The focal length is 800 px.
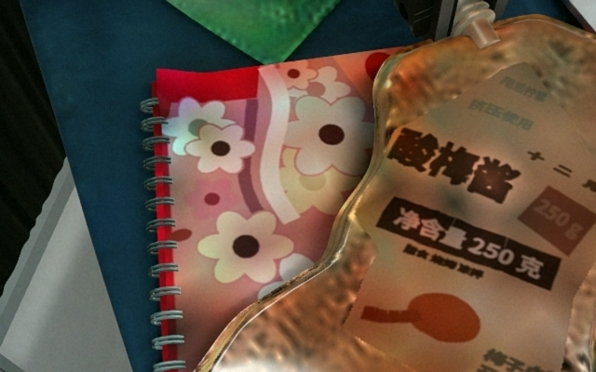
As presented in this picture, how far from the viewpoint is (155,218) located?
0.29 meters

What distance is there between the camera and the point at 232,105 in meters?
0.30

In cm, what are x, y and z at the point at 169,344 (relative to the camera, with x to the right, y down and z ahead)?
(-4.2, 5.2, 25.9)

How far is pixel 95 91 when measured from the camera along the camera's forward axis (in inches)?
12.34

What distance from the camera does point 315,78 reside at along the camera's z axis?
0.30 metres

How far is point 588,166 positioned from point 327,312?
9.7cm

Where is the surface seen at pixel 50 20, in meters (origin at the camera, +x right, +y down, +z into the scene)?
(-0.102, -0.069, 0.330)

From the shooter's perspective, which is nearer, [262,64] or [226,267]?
[226,267]

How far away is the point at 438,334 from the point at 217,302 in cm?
7.6

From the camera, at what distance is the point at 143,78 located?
0.32 m

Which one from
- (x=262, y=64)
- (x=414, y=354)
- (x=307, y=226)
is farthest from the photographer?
(x=262, y=64)

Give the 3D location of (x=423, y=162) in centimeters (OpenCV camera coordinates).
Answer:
(4.0, -0.8, 25.5)

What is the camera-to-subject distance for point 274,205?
281mm

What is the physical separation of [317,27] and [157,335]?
0.468ft

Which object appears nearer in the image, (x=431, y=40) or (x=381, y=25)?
(x=431, y=40)

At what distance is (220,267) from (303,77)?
0.08 m

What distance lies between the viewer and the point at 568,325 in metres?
0.23

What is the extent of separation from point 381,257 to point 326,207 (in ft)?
0.14

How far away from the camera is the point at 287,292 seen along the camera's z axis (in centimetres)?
23.9

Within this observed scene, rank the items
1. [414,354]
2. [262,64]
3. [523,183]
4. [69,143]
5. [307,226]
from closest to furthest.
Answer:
[414,354]
[523,183]
[307,226]
[69,143]
[262,64]

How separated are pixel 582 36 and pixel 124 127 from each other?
0.17 metres

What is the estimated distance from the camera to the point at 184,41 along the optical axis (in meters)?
0.33

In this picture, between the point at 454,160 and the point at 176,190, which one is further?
the point at 176,190
